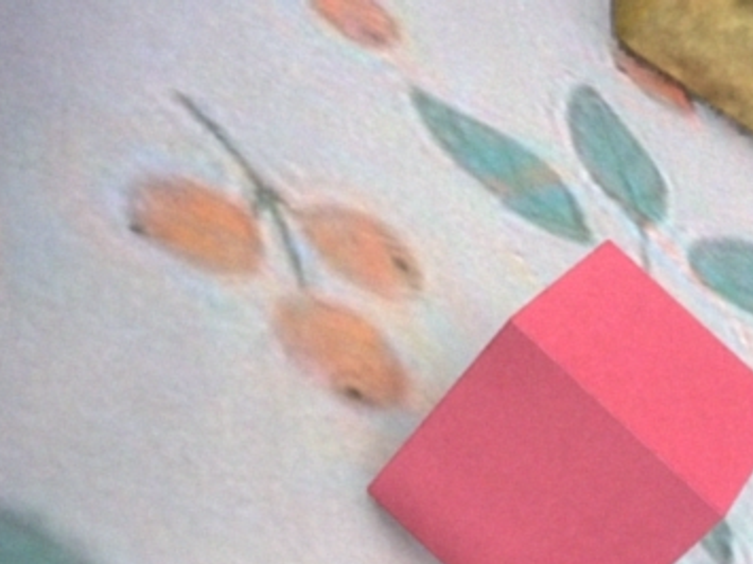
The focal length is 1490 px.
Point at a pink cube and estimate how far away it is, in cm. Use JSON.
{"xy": [650, 401], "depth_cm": 18.2}
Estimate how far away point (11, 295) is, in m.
0.182
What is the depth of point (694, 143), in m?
0.349
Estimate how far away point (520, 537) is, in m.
0.187
